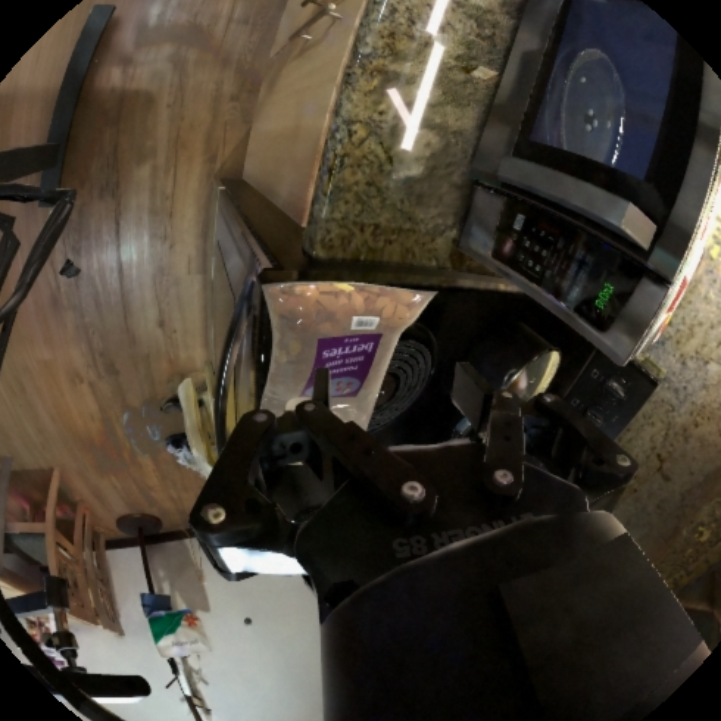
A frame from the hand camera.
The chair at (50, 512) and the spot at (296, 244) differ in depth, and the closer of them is the spot at (296, 244).
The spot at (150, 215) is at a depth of 83.7 centimetres.
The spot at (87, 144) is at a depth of 55.7 centimetres.
